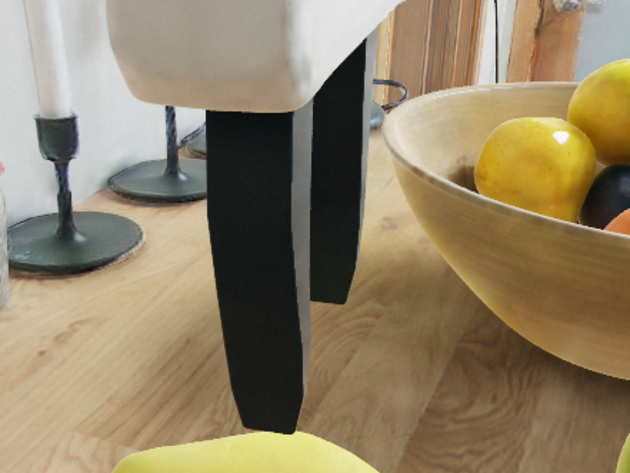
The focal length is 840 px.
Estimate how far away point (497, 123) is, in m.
0.573
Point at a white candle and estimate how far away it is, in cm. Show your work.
Location: (40, 27)
Edge pixels: (28, 38), (62, 33)
Size in the image = sqrt((62 - 28)^2 + (38 - 33)^2) = 34 px
Physical size: about 2.2 cm
Distance from the camera = focal length * physical size / size in the image = 840 * 2.2 / 34 = 54.4 cm
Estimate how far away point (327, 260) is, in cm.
30.8
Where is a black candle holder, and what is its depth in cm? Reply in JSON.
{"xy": [183, 179], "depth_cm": 74.5}
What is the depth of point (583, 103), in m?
0.520
